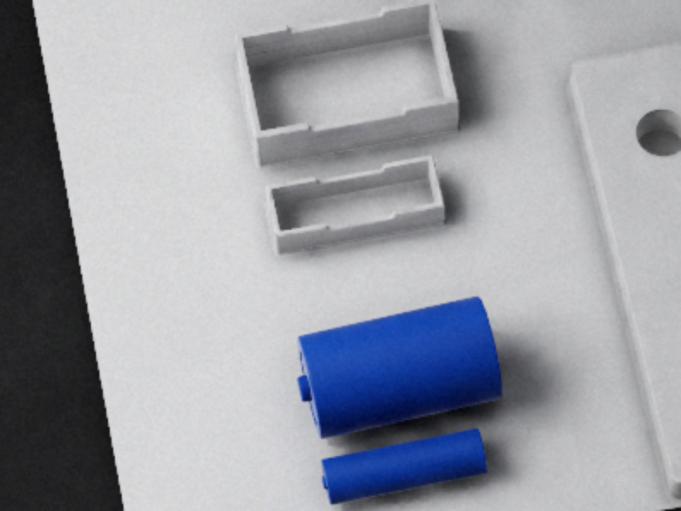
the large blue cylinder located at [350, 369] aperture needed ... 3.2 centimetres
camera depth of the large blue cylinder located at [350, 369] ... 108.8 centimetres
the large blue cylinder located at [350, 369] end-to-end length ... 6.2 centimetres
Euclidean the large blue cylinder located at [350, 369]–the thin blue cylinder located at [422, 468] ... 3.8 centimetres
